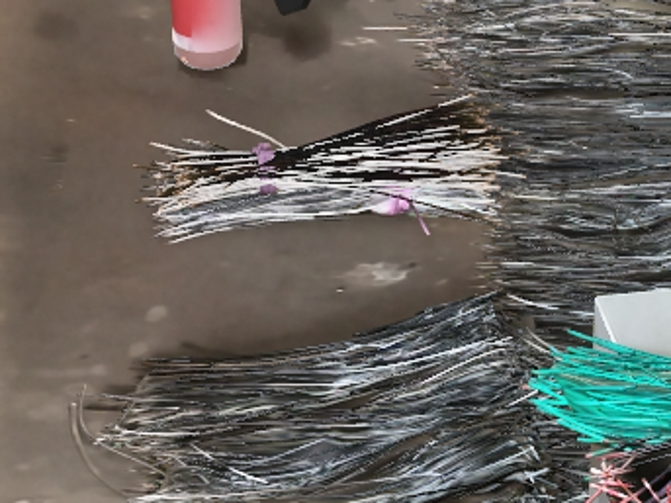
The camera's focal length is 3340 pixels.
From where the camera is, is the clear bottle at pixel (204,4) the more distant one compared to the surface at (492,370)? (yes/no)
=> Yes
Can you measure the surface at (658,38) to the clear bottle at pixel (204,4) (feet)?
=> 1.2
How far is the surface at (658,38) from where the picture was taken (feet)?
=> 8.4
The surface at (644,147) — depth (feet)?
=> 7.8
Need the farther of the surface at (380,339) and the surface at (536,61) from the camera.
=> surface at (536,61)
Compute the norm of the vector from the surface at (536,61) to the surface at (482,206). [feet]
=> 0.7
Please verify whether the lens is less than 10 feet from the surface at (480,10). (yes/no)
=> Yes
